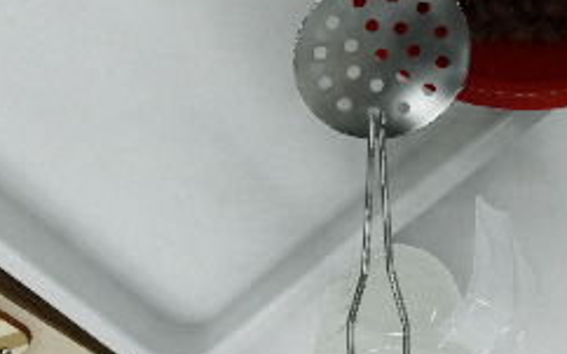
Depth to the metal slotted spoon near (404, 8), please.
~5.8 inches

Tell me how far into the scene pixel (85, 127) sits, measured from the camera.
~11.3 inches

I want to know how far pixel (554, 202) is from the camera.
~11.2 inches

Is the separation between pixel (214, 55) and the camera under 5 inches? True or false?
false

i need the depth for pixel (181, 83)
~10.7 inches

